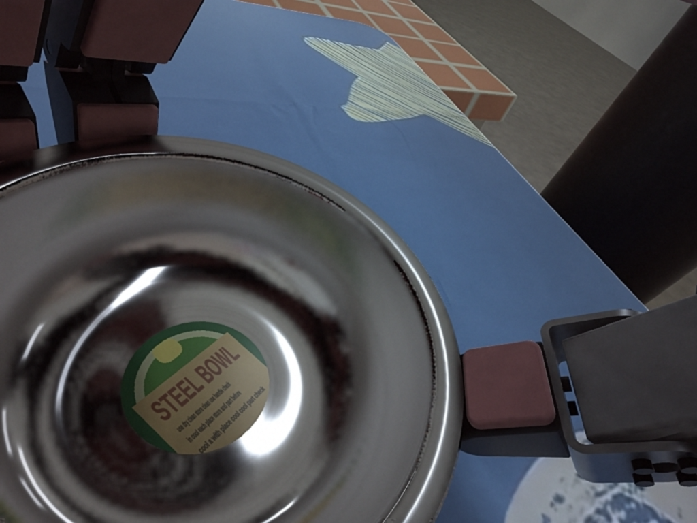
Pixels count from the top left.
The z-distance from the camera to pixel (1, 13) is 8.6 cm.
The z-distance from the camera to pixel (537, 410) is 9.6 cm.
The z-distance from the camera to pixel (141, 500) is 10.8 cm.
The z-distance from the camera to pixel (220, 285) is 15.9 cm.
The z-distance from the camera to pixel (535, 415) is 9.6 cm.
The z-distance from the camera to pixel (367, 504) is 9.8 cm.
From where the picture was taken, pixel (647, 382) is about 9.1 cm away.
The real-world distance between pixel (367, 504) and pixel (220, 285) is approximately 9.5 cm.
